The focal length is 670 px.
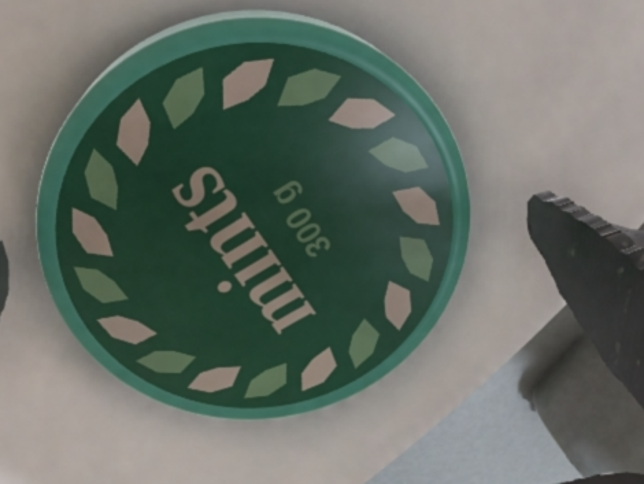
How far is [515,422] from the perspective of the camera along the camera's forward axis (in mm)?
434

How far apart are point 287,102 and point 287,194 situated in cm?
1.8

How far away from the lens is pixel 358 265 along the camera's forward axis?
0.133 meters

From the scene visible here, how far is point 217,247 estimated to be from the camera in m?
0.127

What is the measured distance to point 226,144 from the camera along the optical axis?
0.390 feet

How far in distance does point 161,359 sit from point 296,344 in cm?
2.9

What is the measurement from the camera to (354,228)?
130mm

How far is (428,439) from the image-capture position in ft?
1.408

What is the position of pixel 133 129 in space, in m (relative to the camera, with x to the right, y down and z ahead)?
(-0.034, -0.020, 0.115)

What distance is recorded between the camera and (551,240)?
117 mm

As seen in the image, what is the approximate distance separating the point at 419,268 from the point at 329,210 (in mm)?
23

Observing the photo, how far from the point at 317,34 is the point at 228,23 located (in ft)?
0.052

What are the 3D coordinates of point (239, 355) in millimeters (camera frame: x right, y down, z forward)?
(-17, 24, 138)

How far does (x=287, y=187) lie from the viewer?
0.407 ft
